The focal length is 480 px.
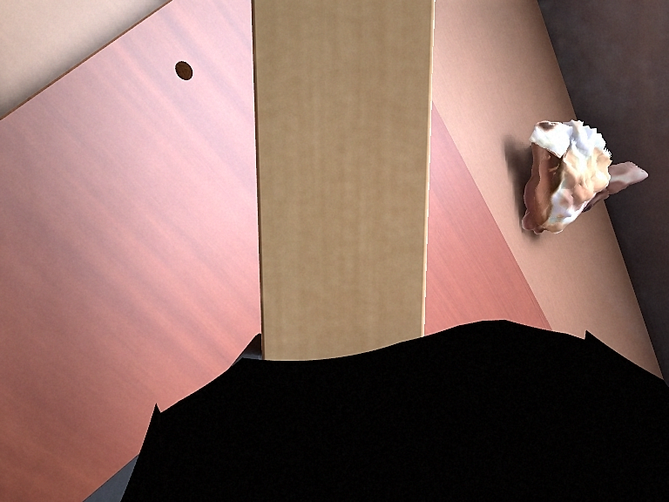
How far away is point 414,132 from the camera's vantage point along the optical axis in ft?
0.34

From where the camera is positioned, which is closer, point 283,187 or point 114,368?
point 283,187

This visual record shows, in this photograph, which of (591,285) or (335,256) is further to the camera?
(591,285)

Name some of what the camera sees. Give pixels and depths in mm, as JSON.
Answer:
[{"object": "crumpled paper", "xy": [553, 206], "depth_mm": 435}]

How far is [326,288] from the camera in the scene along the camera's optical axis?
11.0cm

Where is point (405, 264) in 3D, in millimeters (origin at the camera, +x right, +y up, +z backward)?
(16, -3, -109)

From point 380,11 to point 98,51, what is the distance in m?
0.13

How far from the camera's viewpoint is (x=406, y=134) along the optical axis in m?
0.10

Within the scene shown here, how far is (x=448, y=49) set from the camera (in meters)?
0.38

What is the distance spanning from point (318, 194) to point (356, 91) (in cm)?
2.4

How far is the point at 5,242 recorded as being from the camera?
6.17 inches

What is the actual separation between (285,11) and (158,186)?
114mm

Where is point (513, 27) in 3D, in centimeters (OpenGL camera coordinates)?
(17.1, 21.4, -45.7)

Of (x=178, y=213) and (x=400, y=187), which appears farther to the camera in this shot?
(x=178, y=213)

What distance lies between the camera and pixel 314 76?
10.2 centimetres

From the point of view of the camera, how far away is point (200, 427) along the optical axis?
0.056 ft

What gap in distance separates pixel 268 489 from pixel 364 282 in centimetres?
9.3

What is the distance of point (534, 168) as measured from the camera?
0.46 metres
